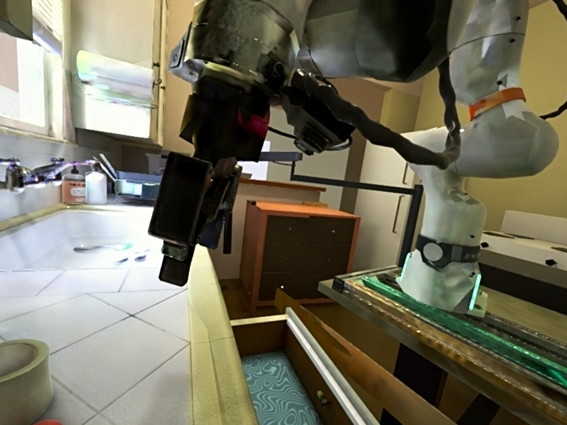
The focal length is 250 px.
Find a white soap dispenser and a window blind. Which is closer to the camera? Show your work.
White soap dispenser: pixel (94, 197), depth ≈ 111.4 cm
Window blind: pixel (54, 23), depth ≈ 94.5 cm
Compare the depths: 94.5 < 111.4
Closer to the camera: window blind
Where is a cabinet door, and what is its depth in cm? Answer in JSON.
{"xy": [159, 0], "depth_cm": 142.8}
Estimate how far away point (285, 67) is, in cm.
19.1
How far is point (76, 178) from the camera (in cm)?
105.2
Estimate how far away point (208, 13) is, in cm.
16.9
